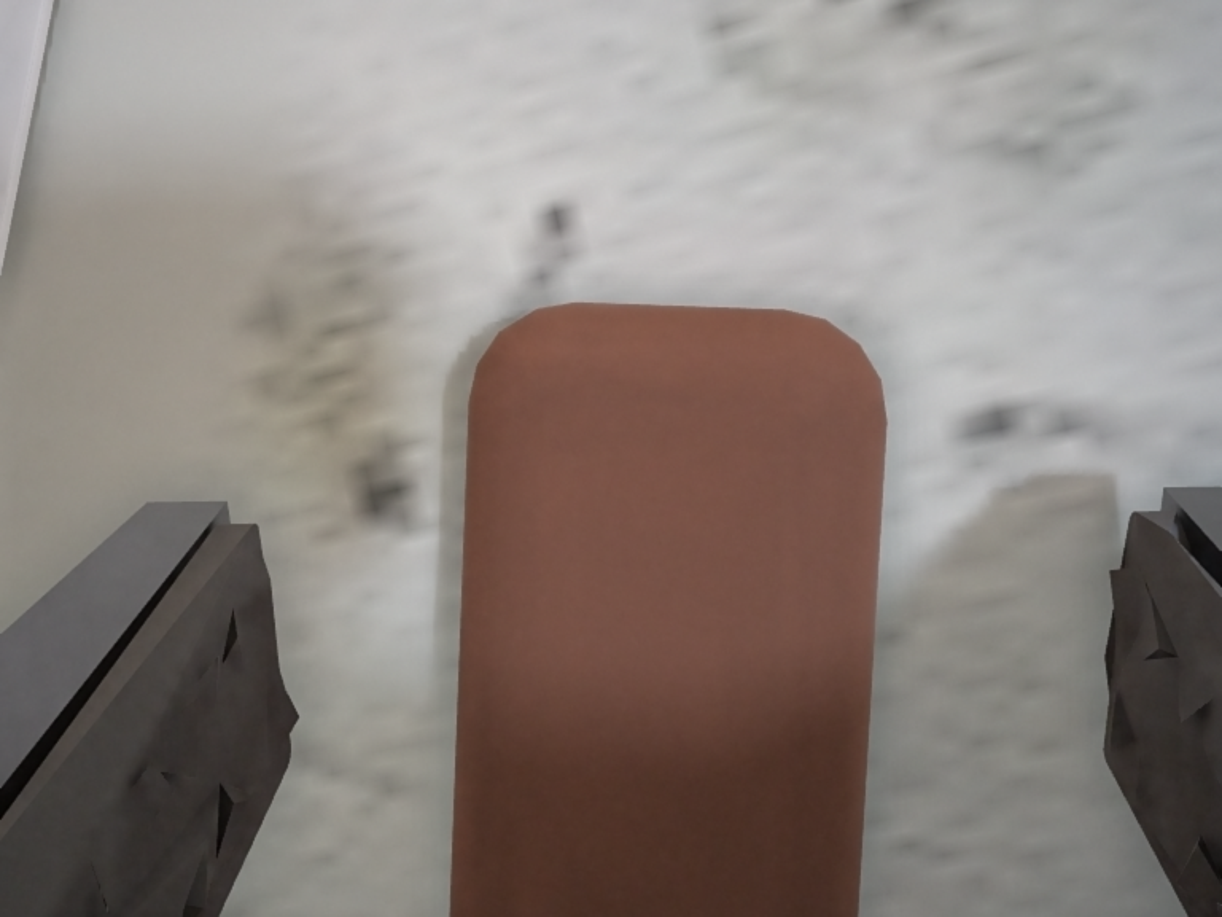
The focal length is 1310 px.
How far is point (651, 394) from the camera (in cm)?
7.0
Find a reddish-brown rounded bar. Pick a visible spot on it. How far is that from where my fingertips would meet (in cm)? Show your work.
Where the fingertips would meet: pixel (689, 637), depth ≈ 7.1 cm
Reddish-brown rounded bar: pixel (731, 636), depth ≈ 6.9 cm
Forward = object depth - fingertip depth = 6.9 - 7.1 = -0.2 cm
Right of the fingertips ≈ 0.2 cm
Down from the fingertips ≈ 0.0 cm
Straight-line distance = √(forward² + right² + down²) = √((-0.2)² + 0.2² + 0.0²) = 0.3 cm
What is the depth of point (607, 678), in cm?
7.1
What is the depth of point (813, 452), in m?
0.069
